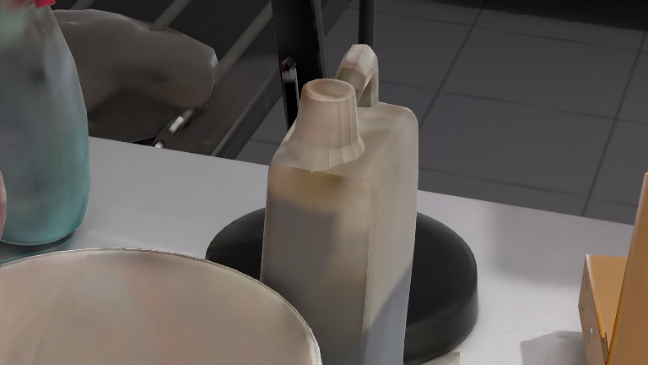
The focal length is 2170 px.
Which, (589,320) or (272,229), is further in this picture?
(589,320)

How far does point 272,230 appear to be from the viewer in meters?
1.033

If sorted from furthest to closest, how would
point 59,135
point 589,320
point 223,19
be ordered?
point 223,19 → point 59,135 → point 589,320

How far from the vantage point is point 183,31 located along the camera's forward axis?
194.8 cm

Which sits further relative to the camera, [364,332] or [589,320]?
[589,320]

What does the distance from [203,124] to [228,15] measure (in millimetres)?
226

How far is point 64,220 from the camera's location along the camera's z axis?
1310 mm

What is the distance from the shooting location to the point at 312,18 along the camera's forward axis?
47.18 inches

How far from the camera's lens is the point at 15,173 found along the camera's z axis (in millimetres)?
1284

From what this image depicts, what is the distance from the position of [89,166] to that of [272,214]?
0.314 metres

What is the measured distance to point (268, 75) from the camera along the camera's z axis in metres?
1.870

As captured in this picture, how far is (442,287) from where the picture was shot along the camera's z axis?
122.9 centimetres

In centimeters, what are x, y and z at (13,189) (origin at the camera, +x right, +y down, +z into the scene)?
(-18.4, 0.4, 128.9)

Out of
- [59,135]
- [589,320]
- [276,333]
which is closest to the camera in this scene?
[276,333]

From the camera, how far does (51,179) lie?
129.1 centimetres

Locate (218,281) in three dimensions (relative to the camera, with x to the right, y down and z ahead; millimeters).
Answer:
(-51, 48, 1053)

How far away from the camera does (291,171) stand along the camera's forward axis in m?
1.019

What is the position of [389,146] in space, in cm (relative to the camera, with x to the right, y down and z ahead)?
(3.1, -1.7, 104.0)

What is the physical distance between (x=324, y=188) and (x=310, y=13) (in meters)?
0.205

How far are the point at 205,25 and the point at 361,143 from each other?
37.27 inches

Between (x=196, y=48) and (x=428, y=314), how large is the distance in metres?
0.728

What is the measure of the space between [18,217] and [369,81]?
1.036ft

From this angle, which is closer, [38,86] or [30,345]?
[30,345]
